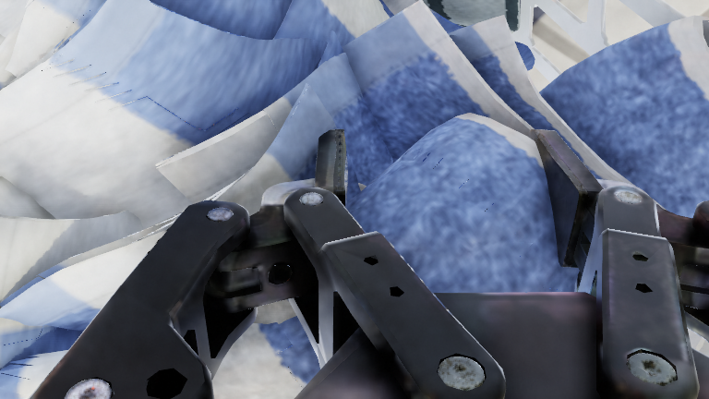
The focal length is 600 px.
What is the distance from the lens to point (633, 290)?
3.66 inches

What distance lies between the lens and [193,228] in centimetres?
11.4

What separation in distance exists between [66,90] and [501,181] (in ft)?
0.373

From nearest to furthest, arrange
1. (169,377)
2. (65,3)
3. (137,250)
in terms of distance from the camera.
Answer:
(169,377) → (137,250) → (65,3)

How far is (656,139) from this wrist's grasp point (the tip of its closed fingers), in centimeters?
6.7

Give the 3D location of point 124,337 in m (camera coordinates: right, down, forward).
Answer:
(-0.034, 0.020, 0.088)

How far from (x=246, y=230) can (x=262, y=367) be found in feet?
0.133

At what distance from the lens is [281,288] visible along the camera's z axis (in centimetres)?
12.6

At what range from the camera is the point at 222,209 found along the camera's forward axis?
12.0 centimetres

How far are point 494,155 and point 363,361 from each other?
8.4cm

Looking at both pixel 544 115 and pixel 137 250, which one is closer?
pixel 137 250

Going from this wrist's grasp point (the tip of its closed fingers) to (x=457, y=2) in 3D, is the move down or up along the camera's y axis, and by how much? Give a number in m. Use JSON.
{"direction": "up", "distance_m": 0.069}

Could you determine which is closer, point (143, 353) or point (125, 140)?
point (143, 353)

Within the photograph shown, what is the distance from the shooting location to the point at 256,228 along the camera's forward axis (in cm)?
12.5

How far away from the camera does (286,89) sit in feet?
0.583

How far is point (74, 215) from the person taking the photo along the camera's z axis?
0.187 m

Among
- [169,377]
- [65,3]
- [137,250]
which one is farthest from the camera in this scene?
[65,3]

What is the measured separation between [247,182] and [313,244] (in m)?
0.032

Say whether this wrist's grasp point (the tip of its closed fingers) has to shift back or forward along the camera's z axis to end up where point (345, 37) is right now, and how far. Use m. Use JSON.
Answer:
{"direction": "forward", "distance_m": 0.028}

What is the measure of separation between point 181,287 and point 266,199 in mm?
40

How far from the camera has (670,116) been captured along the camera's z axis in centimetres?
17.3

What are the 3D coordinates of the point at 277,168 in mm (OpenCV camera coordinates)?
(-18, -7, 143)

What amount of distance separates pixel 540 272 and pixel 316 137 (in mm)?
66

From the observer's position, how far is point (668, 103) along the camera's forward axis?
0.567 feet

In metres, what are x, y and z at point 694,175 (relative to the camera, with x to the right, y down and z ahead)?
(0.098, -0.007, 0.173)

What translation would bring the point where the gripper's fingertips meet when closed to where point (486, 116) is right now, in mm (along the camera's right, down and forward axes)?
(16, -12, 1)

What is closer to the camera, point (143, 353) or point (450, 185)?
point (143, 353)
